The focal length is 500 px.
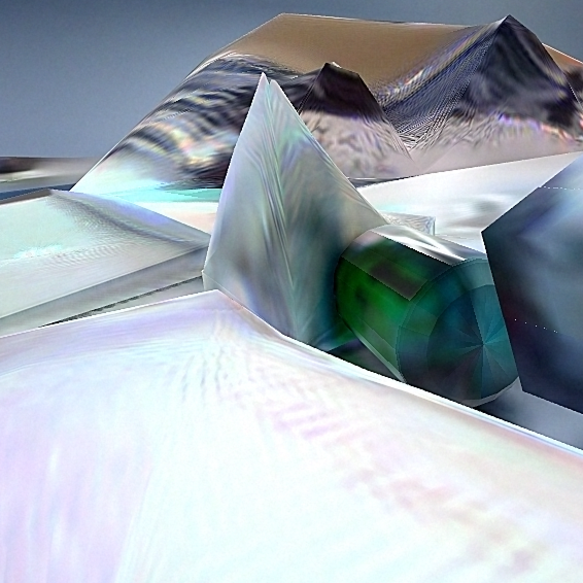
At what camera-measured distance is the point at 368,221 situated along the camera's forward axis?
0.163 m

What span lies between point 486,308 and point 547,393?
0.023 meters

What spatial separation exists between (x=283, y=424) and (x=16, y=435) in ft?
0.103

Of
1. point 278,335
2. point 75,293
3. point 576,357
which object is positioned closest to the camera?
point 576,357

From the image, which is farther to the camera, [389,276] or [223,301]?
[223,301]

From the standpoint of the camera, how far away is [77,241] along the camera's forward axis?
0.362m

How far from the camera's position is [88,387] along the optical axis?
0.069 metres

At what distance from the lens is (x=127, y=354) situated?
87mm

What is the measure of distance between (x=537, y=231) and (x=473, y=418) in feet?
0.134

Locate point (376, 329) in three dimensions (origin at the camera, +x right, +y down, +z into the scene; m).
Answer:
(0.021, 0.009, 0.123)

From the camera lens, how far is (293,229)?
0.488ft

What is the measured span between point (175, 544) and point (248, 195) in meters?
0.124

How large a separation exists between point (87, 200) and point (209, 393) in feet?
1.571

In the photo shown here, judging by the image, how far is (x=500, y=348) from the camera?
114 mm

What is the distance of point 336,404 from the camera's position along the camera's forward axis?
0.070 meters

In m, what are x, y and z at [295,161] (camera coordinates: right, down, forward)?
(0.001, -0.039, 0.150)

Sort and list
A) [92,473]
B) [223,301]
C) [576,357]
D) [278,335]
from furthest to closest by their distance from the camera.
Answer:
[223,301] → [278,335] → [576,357] → [92,473]

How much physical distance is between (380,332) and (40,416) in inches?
3.16

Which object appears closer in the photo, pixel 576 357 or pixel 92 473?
pixel 92 473

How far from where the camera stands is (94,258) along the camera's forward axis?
0.276 m

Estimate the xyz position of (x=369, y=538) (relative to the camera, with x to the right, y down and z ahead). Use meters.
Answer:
(0.007, 0.022, 0.045)

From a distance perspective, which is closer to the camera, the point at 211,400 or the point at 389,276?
the point at 211,400

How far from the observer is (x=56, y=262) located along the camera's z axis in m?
0.280
